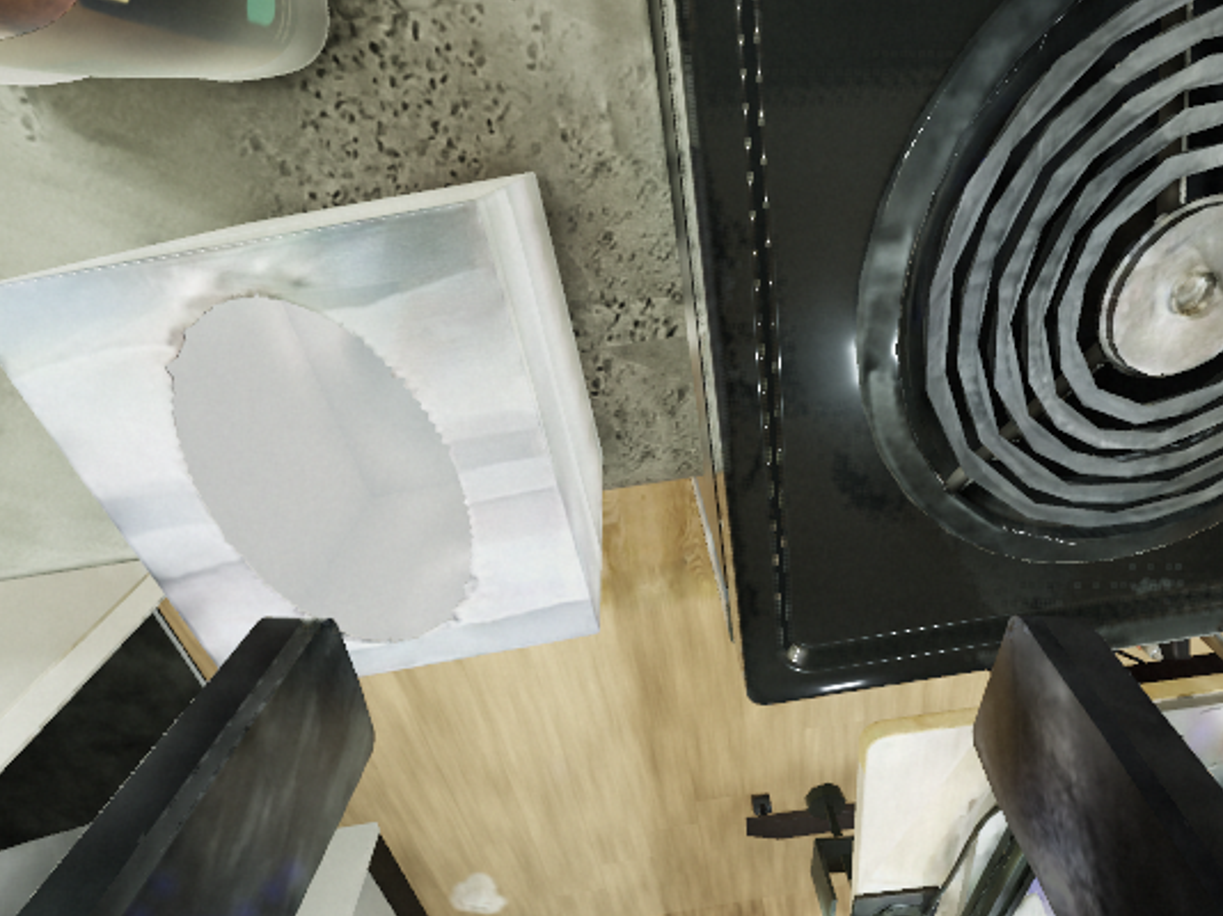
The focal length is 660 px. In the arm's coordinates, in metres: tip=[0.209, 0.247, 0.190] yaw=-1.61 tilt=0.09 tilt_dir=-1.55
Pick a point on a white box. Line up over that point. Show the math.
White box: at (250, 443)
Going straight down, the gripper lands at: (630, 294)
Offset right in the picture ≈ -0.097 m
Offset up in the picture ≈ -0.008 m
Picture right, in the arm's axes = (cos(yaw), sin(yaw)) = (cos(-1.61), sin(-1.61)) = (-0.039, -0.999)
Picture up, in the arm's axes = (-sin(yaw), cos(yaw)) = (0.999, -0.039)
Move = offset right × picture right + offset up × picture up = -0.097 × (-0.039, -0.999) + (-0.008) × (0.999, -0.039) = (-0.004, 0.097) m
New position = tip + move = (0.209, 0.247) + (-0.004, 0.097) = (0.205, 0.344) m
Distance to move = √((-0.004)² + 0.097²) = 0.097 m
Lined up before the move (within 0.02 m)? 0.097 ≥ 0.02, so no
